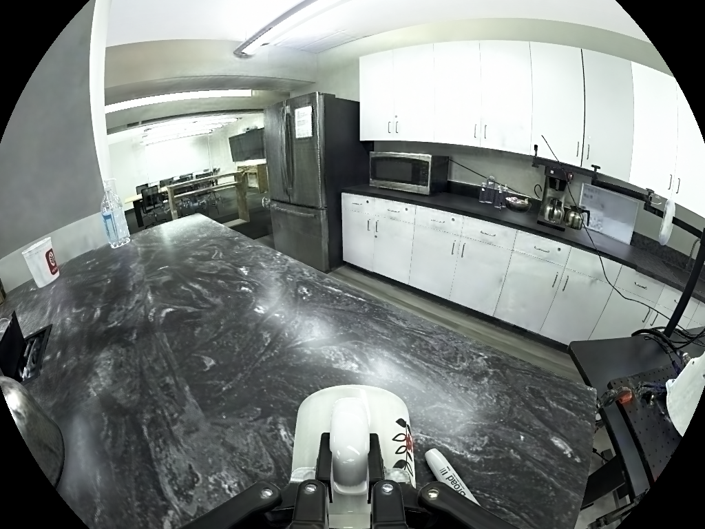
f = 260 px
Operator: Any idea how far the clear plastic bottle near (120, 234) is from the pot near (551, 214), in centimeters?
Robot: 244.9
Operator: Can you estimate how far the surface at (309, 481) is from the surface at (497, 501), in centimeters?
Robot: 23.0
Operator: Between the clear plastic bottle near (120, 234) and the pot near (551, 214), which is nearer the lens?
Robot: clear plastic bottle
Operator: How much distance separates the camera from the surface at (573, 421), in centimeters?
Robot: 20.5
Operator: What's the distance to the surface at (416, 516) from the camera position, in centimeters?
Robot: 6.5
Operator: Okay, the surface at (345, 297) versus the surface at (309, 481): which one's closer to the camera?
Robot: surface at (309, 481)
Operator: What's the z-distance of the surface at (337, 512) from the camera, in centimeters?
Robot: 9.8
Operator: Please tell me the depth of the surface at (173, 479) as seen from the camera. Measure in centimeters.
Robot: 15.8
